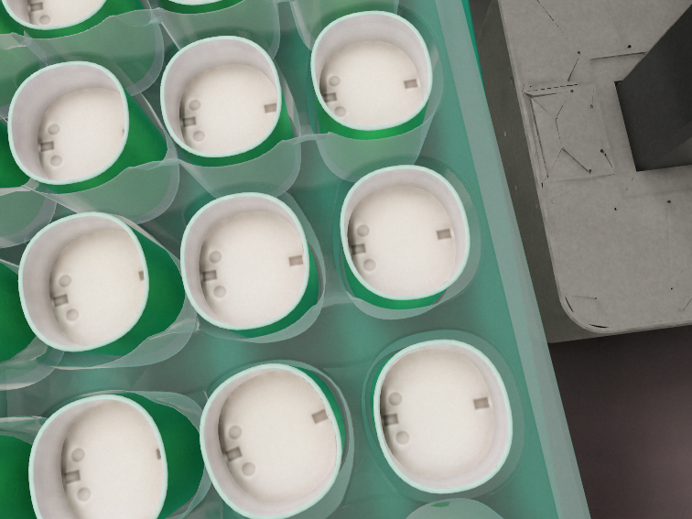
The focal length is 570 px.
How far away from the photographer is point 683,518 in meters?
0.837

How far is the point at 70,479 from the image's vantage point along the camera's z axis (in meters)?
0.127

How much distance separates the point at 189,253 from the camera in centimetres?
13.0

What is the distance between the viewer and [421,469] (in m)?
0.126

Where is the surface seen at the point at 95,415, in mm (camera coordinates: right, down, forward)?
(-57, 35, 130)

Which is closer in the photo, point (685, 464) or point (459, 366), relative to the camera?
point (459, 366)

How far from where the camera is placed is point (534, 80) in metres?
0.730

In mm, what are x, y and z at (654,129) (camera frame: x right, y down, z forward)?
(352, -148, 655)

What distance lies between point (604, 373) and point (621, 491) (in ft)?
0.560

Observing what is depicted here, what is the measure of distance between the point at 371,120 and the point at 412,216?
2.7 centimetres

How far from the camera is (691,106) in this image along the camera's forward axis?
58.4 cm

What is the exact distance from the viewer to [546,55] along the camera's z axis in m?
0.736

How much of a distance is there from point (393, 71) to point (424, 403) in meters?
0.082

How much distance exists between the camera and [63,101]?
14.6cm

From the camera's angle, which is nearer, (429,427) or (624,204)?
(429,427)

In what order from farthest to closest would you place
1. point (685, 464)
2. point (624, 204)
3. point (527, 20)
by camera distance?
point (685, 464), point (527, 20), point (624, 204)

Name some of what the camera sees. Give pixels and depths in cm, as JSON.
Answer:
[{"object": "green cylinder", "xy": [260, 243], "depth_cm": 13.7}]

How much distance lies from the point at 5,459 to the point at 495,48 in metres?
0.795
